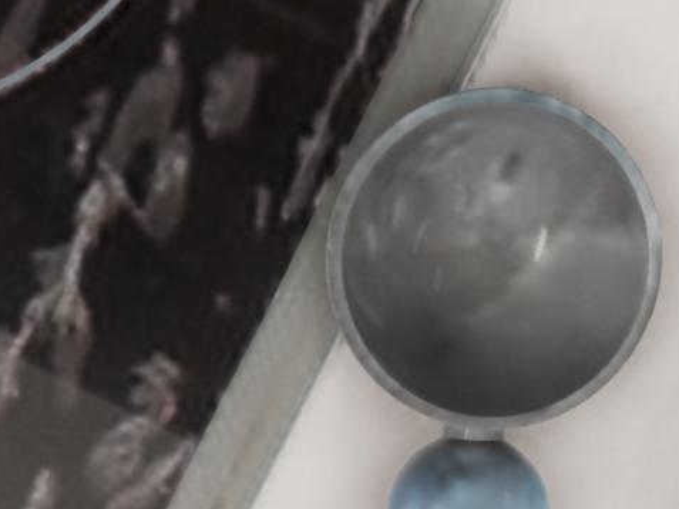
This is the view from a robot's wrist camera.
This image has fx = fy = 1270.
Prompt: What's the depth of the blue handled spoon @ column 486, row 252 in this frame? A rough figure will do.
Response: 15 centimetres

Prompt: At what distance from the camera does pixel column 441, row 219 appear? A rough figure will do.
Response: 15 centimetres

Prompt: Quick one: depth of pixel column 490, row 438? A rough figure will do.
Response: 14 centimetres

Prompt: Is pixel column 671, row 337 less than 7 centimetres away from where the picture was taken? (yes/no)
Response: no

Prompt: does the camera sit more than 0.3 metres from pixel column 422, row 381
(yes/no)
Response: no

